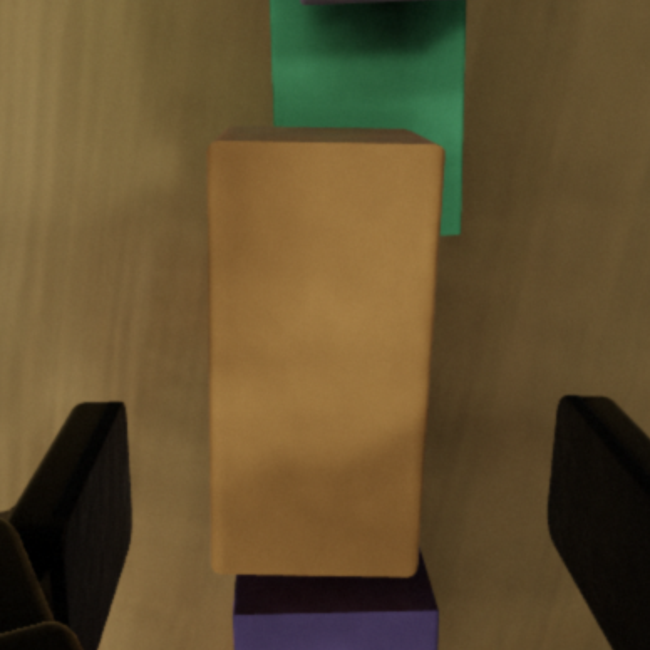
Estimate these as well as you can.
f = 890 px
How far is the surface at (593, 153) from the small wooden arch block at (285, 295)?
141 millimeters
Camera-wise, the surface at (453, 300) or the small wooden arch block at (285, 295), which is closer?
the small wooden arch block at (285, 295)
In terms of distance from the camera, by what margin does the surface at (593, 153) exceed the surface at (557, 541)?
125 millimeters
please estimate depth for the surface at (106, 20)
234 millimeters
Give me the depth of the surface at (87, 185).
245 millimeters
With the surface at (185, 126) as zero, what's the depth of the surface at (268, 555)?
-88 millimeters
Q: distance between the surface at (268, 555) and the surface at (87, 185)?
133 millimeters
